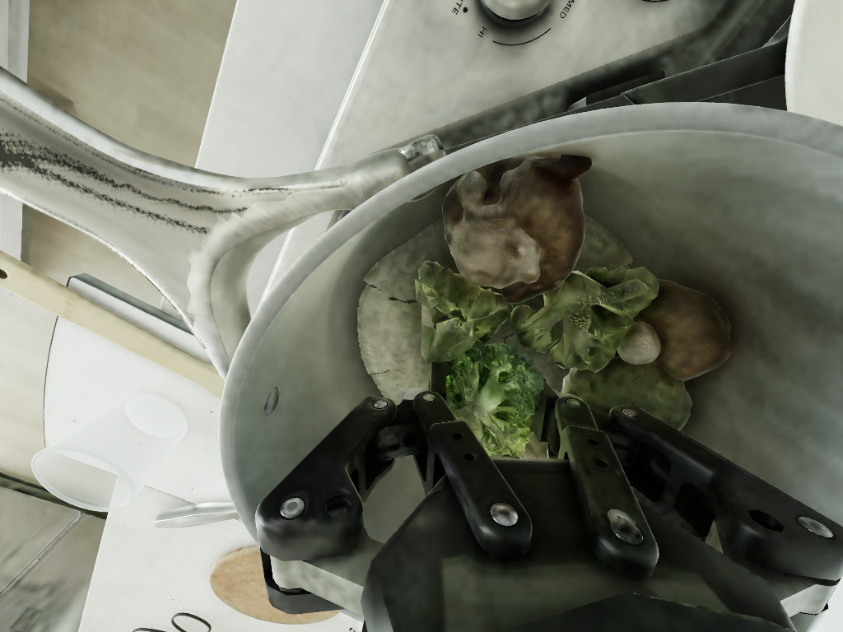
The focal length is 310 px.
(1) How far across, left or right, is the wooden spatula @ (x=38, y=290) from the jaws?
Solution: left: 307 mm
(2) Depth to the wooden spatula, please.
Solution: around 221 mm
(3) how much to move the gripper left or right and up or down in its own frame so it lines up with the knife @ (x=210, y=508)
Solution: left: 256 mm, down: 208 mm
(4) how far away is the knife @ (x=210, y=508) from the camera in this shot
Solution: around 327 mm
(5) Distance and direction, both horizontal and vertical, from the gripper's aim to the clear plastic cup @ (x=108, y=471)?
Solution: left: 295 mm, down: 118 mm
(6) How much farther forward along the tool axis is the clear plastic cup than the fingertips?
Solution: around 55 mm
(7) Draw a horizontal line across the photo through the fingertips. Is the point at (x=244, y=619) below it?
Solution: yes
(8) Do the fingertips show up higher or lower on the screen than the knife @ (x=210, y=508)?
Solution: higher
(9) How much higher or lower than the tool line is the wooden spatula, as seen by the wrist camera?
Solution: up: 35 mm
